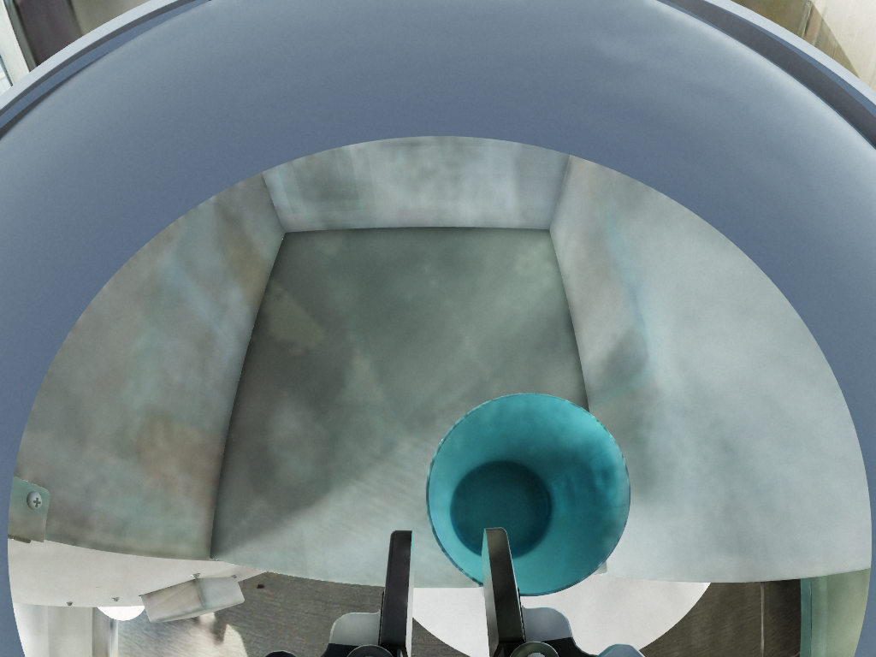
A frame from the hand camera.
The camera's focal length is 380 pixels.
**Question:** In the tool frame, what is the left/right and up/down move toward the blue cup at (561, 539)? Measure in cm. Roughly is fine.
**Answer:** Right: 6 centimetres, down: 5 centimetres.

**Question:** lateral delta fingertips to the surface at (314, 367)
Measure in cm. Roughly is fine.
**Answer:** Left: 9 centimetres.

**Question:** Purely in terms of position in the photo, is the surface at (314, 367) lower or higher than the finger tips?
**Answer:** Higher.

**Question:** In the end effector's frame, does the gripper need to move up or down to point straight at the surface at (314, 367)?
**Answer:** Down.

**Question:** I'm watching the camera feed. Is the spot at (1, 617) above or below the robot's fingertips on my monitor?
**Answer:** Below.

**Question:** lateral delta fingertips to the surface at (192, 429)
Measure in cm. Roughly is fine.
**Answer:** Left: 14 centimetres.

